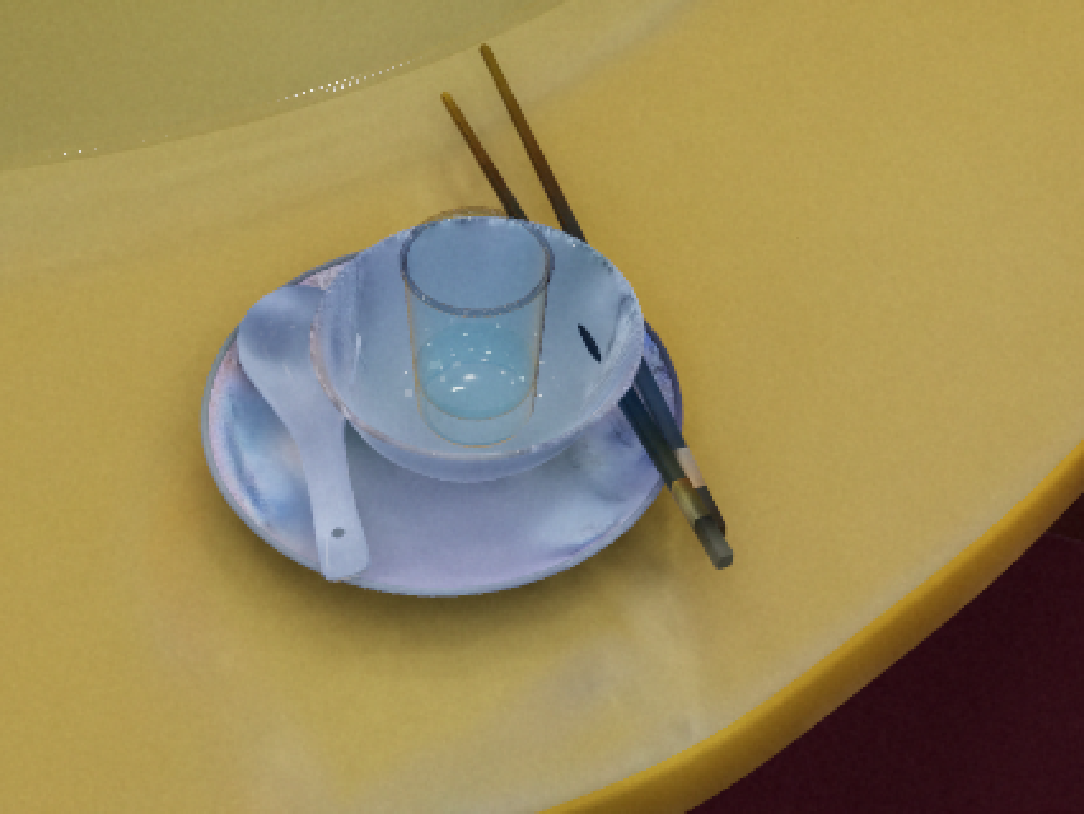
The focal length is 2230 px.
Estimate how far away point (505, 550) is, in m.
0.752
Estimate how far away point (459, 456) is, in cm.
72.0
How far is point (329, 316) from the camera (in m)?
0.764
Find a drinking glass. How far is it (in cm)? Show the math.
Location: (456, 342)
Opposite edges: (477, 206), (477, 447)
Apparent size = 447 - 206 = 241 px
Real size: about 8.3 cm
Distance from the camera = focal length * real size / apparent size = 2230 * 8.3 / 241 = 76.8 cm
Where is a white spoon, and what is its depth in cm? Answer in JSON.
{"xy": [268, 362], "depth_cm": 78.6}
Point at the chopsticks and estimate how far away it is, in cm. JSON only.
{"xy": [650, 443], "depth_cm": 75.2}
